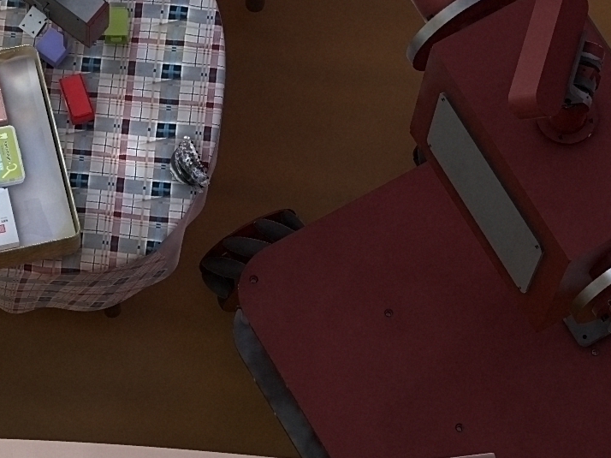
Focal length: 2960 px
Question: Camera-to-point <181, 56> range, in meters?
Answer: 4.09 m

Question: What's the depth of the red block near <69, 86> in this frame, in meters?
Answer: 4.04 m

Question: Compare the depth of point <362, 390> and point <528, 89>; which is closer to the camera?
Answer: point <528, 89>

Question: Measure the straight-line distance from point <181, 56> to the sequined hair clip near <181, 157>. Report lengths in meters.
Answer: 0.16 m

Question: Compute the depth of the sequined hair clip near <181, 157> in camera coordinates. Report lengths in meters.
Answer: 4.02 m

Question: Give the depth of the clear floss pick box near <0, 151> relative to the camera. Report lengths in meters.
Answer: 3.99 m

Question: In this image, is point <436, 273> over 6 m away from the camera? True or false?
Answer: false

